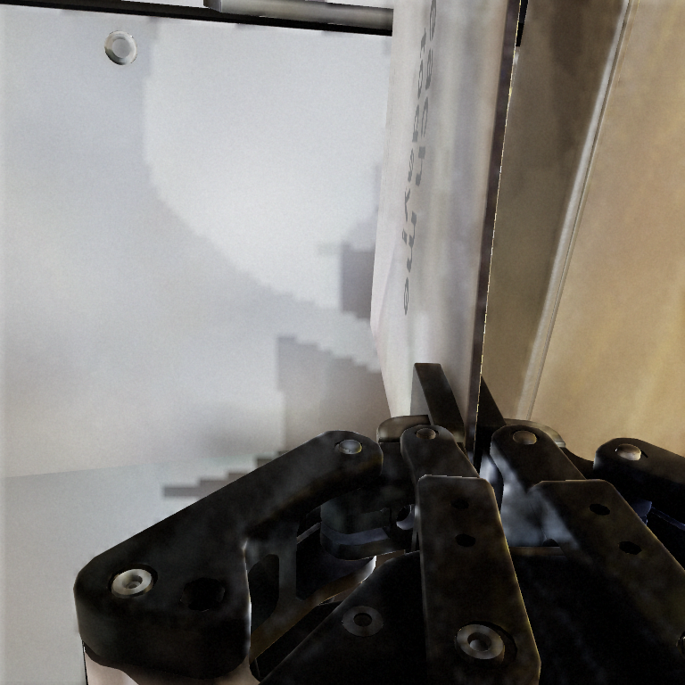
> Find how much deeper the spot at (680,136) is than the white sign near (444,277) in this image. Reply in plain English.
Looks like 177 mm.
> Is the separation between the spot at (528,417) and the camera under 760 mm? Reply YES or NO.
YES
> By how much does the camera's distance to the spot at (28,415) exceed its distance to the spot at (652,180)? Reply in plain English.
1341 mm farther.
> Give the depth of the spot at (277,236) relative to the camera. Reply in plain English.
Roughly 1653 mm.
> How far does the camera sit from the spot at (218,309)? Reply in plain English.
1702 mm from the camera.
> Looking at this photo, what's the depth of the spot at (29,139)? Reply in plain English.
Maybe 1405 mm.
